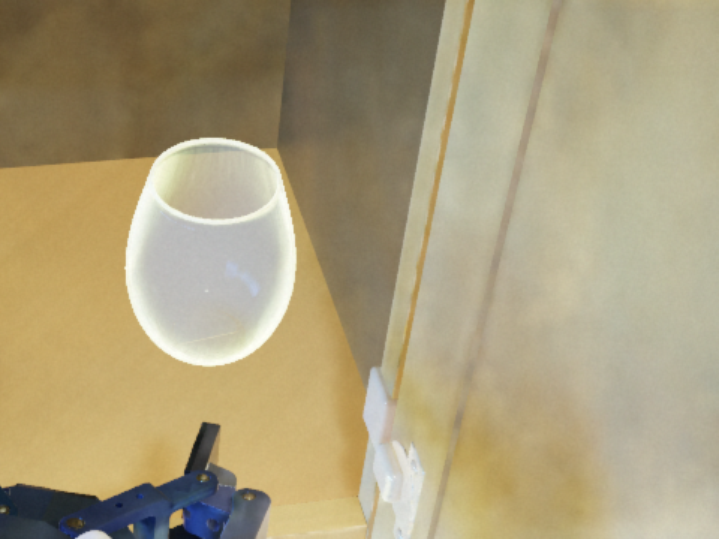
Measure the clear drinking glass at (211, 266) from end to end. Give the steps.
Physical span ≈ 11.7 cm
Endpoints: (211, 137), (211, 364)
Span in pixels = 364 − 137 = 227 px
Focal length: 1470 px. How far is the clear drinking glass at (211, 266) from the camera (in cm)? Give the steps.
Distance = focal length × physical span ÷ span in pixels = 1470 × 11.7 ÷ 227 = 75.8 cm
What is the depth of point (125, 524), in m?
0.504
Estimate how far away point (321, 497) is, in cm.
72.1
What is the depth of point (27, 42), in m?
0.845
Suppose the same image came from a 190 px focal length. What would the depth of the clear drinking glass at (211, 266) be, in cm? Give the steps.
Distance = focal length × physical span ÷ span in pixels = 190 × 11.7 ÷ 227 = 9.8 cm
